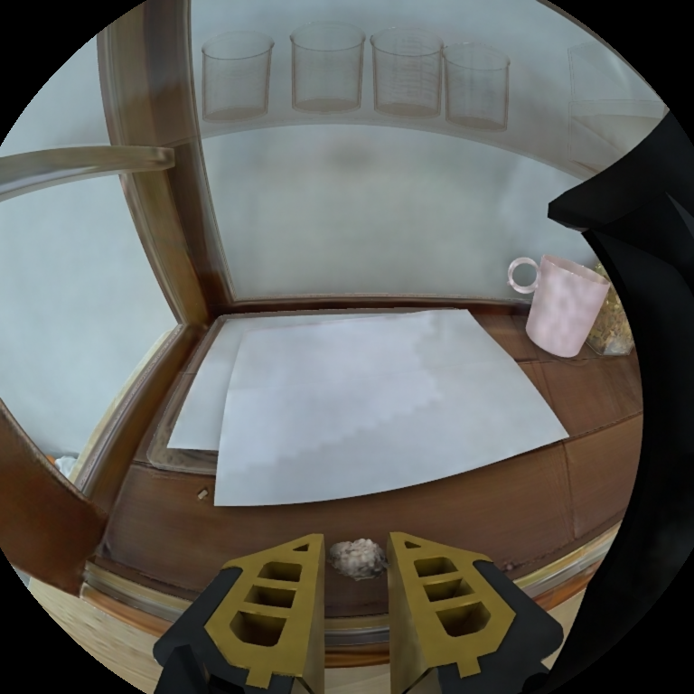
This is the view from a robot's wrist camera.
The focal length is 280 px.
As seen in the photo, which lies farther from the camera: the clear tray at (x=185, y=456) or the paper sheet at (x=437, y=381)?
[A] the paper sheet
[B] the clear tray
A
As seen in the photo, which lies farther from the camera: the pink mug at (x=574, y=308) or point (x=476, y=308)?
[A] the pink mug at (x=574, y=308)
[B] point (x=476, y=308)
B
As seen in the photo, which lies farther from the camera: point (x=339, y=439) or point (x=248, y=540)?
[A] point (x=339, y=439)
[B] point (x=248, y=540)
A
As seen in the photo, which lies farther from the camera: point (x=198, y=268) or point (x=192, y=190)?
[A] point (x=198, y=268)
[B] point (x=192, y=190)
A
As seen in the photo, which lies farther from the camera: point (x=593, y=214) or point (x=559, y=484)?
[A] point (x=559, y=484)
[B] point (x=593, y=214)
A
